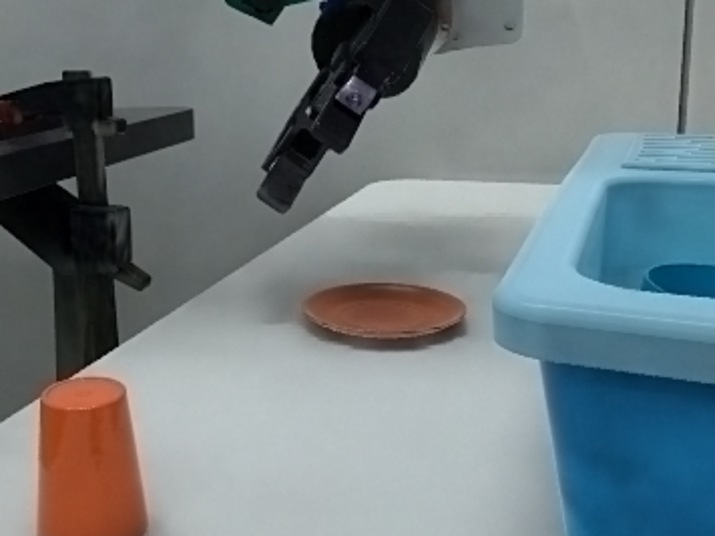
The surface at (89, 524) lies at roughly 12 inches from the camera.
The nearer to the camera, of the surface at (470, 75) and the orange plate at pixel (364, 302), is the orange plate at pixel (364, 302).
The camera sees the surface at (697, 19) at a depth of 38 inches.
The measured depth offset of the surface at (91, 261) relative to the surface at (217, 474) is 7 inches.
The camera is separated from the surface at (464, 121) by 41 inches.
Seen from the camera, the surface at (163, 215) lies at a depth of 46 inches.
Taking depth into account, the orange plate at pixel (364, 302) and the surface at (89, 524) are 12 inches apart.
